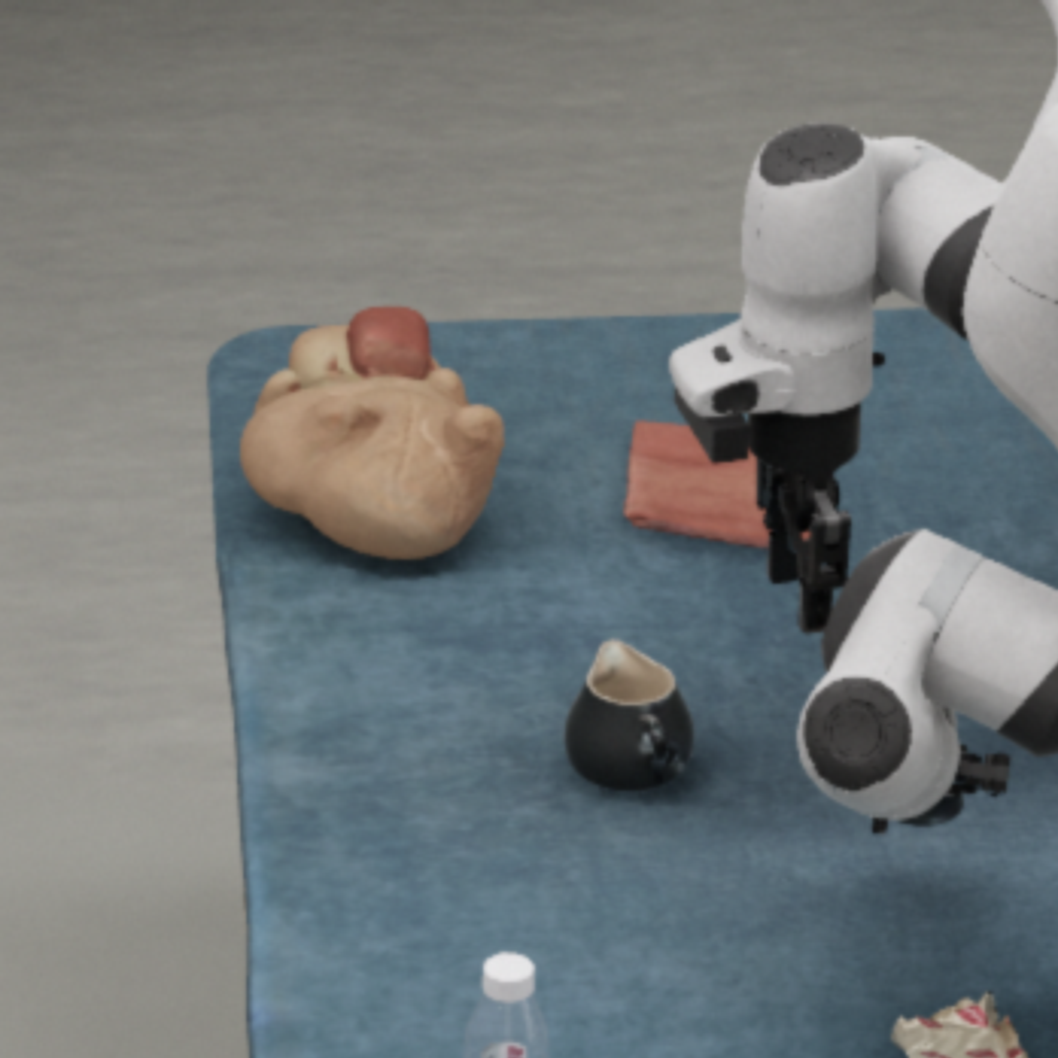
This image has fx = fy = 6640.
Would you mind estimating how wide the black pitcher is in feet? Leave out the unit.
0.3
How far does the black pitcher at (x=655, y=746) sit from the tan plush toy at (x=305, y=445) in feet? Leave out the unit.
1.4
How far does the tan plush toy lie from the point of view of this shot in feet? Leave out the unit.
15.8
